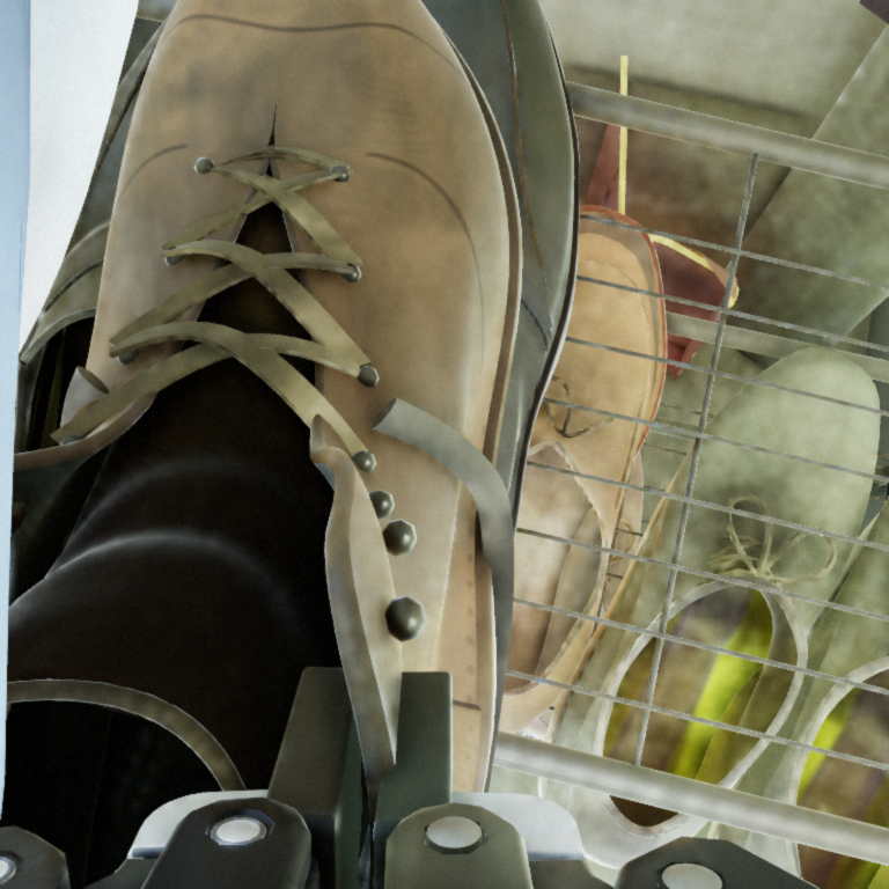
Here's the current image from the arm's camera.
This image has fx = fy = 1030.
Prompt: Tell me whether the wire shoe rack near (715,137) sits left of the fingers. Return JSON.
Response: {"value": false}

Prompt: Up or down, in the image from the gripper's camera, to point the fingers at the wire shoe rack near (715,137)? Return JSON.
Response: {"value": "up"}

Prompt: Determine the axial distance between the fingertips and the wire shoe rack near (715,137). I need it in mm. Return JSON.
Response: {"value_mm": 344}

